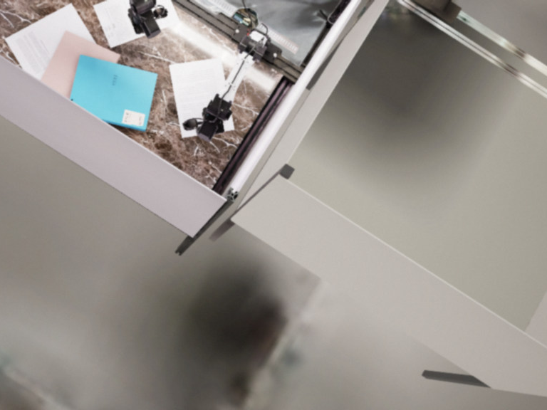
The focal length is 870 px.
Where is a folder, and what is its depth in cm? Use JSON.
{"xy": [125, 92], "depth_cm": 337.9}
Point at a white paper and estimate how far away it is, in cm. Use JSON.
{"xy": [45, 40], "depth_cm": 339.7}
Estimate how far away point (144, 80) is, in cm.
340.2
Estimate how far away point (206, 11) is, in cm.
348.6
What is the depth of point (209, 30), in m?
3.476
